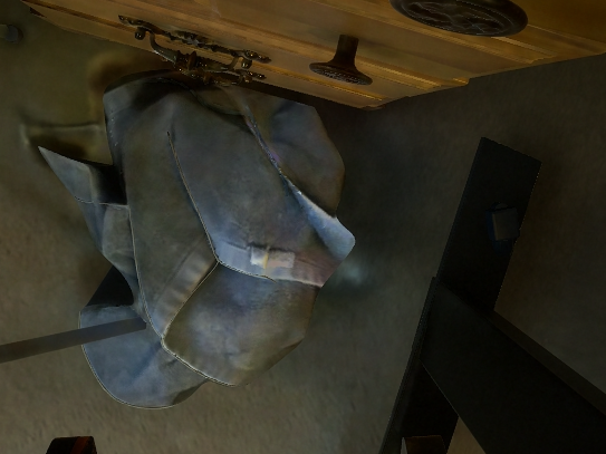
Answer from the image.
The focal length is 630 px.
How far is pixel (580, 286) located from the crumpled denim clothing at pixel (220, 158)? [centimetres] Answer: 54.9 cm
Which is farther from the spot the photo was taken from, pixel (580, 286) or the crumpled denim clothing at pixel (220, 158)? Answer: pixel (580, 286)
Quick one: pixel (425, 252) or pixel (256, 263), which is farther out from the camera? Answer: pixel (425, 252)
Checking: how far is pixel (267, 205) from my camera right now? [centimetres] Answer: 62.8 cm
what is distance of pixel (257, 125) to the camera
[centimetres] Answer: 67.1 cm
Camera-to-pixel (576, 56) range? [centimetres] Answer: 25.3 cm
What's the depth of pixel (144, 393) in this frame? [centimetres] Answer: 70.8 cm
